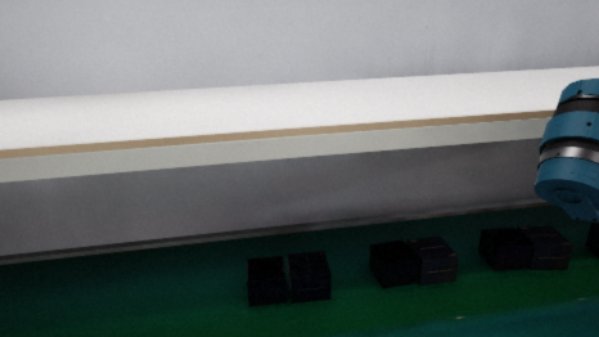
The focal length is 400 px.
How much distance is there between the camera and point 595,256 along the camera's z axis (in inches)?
41.86

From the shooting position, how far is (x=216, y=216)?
1.176 m

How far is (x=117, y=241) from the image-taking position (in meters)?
1.151

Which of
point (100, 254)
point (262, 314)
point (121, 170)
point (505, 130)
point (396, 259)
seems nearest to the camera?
point (121, 170)

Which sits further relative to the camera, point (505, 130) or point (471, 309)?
point (471, 309)

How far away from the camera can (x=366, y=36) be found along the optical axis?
3.470 feet

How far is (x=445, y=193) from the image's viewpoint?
4.208ft

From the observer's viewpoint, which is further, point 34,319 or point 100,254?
point 100,254

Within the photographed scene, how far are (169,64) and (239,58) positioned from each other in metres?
0.179

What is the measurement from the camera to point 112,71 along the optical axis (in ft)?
3.221

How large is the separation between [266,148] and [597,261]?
37.20 inches

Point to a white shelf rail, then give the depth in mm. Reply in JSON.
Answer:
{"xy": [469, 134], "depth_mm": 721}

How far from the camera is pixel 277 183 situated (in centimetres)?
117.0

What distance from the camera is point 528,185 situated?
4.355 feet

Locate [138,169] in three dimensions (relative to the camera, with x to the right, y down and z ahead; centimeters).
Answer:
(-26.2, 0.1, 64.2)

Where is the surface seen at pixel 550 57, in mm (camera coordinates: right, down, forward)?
(737, -327, 1171)

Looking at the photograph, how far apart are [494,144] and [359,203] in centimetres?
46.0

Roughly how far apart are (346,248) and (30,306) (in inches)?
31.22
